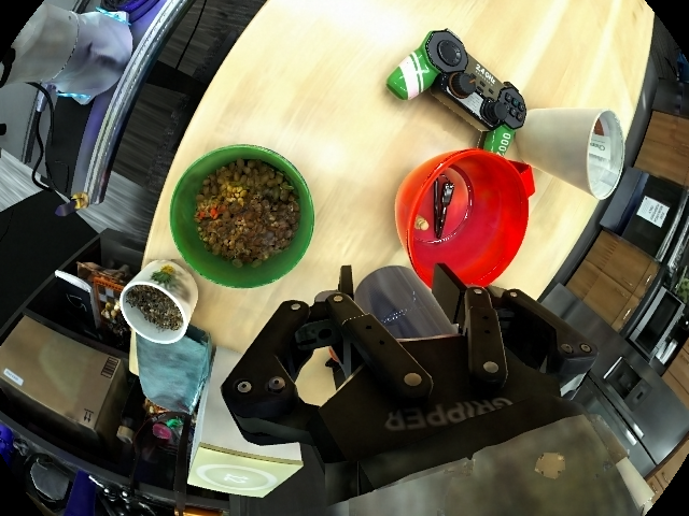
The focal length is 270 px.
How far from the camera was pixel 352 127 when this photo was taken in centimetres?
24.1

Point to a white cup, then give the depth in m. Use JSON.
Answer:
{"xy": [547, 138], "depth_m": 0.216}

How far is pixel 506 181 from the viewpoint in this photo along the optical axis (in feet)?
0.77

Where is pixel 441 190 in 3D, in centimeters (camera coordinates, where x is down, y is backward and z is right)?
(-7.4, -28.0, 10.7)

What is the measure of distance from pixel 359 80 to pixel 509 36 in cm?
21.2

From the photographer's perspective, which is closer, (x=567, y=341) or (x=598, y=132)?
(x=567, y=341)

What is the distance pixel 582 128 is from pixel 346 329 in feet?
0.92

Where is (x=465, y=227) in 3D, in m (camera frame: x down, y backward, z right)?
(-0.037, -0.306, 0.146)

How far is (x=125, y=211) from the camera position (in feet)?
3.54

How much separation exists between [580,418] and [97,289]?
1229mm

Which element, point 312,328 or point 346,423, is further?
point 312,328

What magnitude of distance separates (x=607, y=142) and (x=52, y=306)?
1631mm

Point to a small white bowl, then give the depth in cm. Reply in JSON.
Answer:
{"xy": [156, 273], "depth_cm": 22.9}

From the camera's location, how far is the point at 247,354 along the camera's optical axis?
0.08 m

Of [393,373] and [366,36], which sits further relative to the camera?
[366,36]

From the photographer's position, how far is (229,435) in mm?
223

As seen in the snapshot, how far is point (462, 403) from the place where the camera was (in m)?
0.07

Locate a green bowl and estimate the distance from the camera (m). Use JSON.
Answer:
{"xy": [265, 275], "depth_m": 0.233}

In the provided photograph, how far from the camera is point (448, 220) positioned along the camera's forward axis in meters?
0.30

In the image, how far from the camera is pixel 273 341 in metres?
0.09

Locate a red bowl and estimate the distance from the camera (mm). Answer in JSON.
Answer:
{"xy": [495, 186], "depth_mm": 255}
